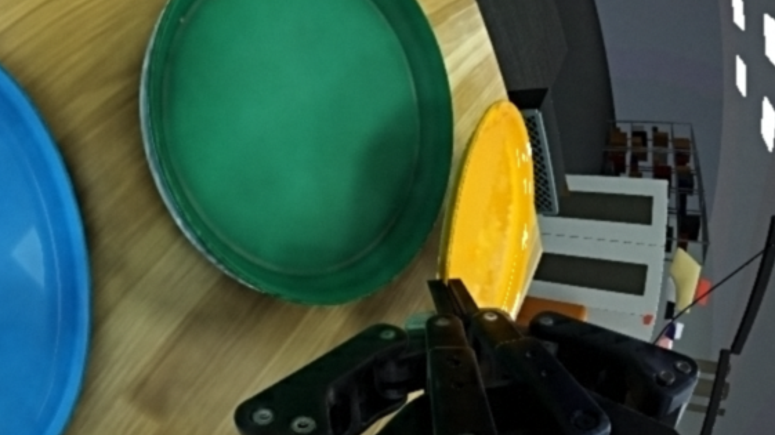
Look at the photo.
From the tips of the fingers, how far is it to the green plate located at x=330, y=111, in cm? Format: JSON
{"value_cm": 10.6}

